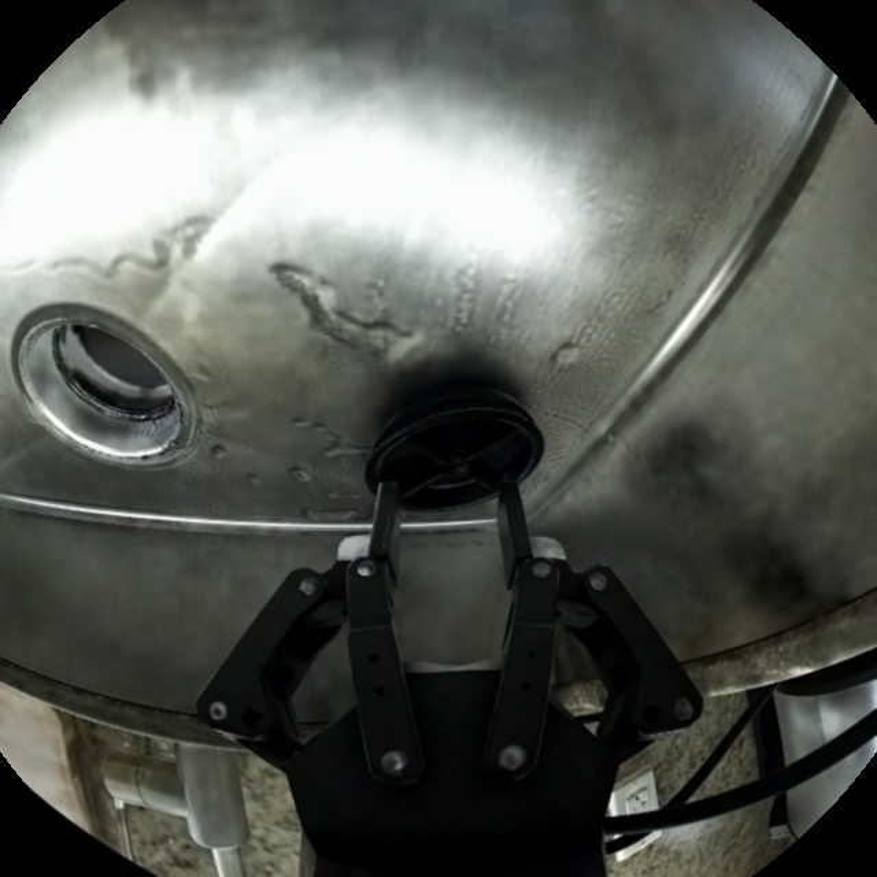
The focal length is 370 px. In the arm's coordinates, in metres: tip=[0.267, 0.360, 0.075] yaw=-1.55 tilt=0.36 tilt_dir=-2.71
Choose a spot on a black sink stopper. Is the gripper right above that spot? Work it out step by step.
Black sink stopper: pixel (450, 441)
Going straight down, the gripper lands at: (442, 460)
Offset right in the picture ≈ 0.006 m
Offset up in the picture ≈ -0.002 m
Picture right, in the arm's axes = (cos(yaw), sin(yaw)) = (cos(-1.55), sin(-1.55)) = (0.021, -1.000)
Picture up, in the arm's axes = (-sin(yaw), cos(yaw)) = (1.000, 0.021)
Move = offset right × picture right + offset up × picture up = 0.006 × (0.021, -1.000) + (-0.002) × (1.000, 0.021) = (-0.002, -0.006) m
New position = tip + move = (0.267, 0.360) + (-0.002, -0.006) = (0.265, 0.354) m
Distance to move = √((-0.002)² + (-0.006)²) = 0.006 m
Lined up (within 0.02 m)? 0.006 < 0.02, so yes
